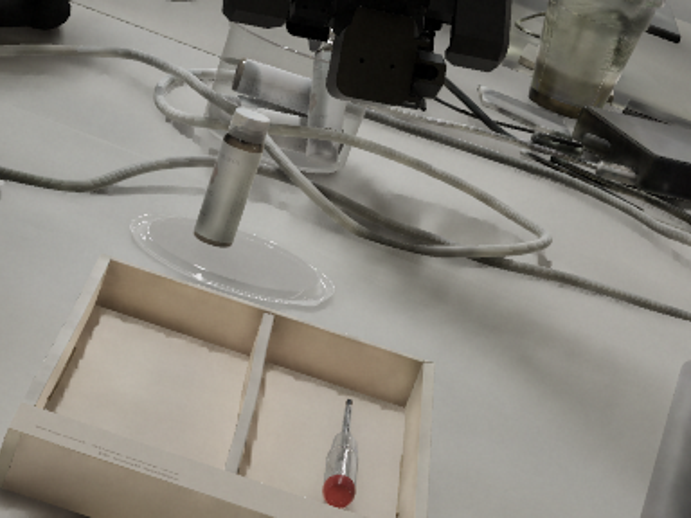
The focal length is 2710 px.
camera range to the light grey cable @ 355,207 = 1.72 metres
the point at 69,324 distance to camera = 1.27 metres
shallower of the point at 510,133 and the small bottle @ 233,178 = the small bottle @ 233,178
